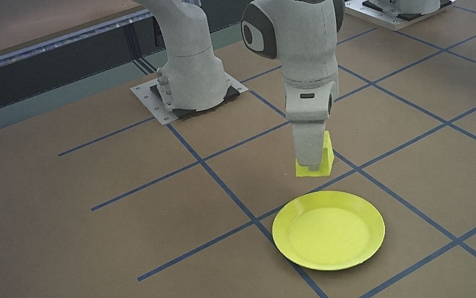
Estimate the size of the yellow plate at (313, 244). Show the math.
Actual size ≈ 18.6 cm
Edge pixels: (272, 230), (384, 230)
Size in pixels = 384 − 272 = 112 px
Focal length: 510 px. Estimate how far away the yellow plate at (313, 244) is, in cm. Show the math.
Distance = focal length × actual size ÷ size in pixels = 510 × 18.6 ÷ 112 = 84.7 cm
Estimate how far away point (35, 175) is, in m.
1.16
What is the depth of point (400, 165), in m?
1.00
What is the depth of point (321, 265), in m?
0.82
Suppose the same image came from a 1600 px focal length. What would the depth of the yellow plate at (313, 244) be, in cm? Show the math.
Distance = focal length × actual size ÷ size in pixels = 1600 × 18.6 ÷ 112 = 265.7 cm
